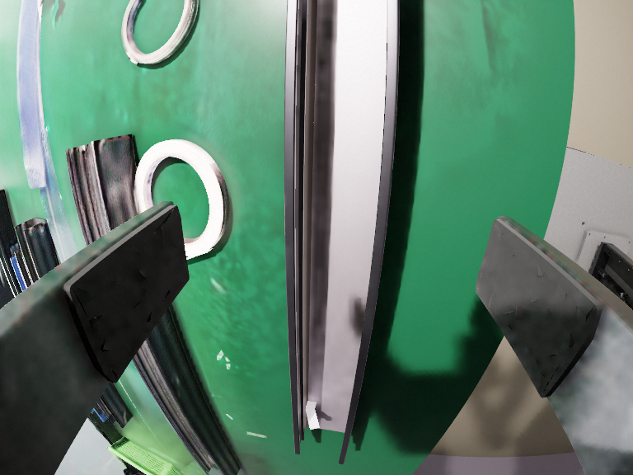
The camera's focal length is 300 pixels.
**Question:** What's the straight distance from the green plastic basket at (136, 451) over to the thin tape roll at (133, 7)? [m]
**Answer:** 1.068 m

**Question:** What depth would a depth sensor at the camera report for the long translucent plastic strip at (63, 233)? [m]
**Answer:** 0.325 m

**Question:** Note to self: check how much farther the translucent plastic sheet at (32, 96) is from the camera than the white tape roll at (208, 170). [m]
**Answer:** 0.041 m

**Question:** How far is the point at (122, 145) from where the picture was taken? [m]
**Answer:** 0.219 m

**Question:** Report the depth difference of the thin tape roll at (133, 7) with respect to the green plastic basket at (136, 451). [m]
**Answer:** -0.462 m

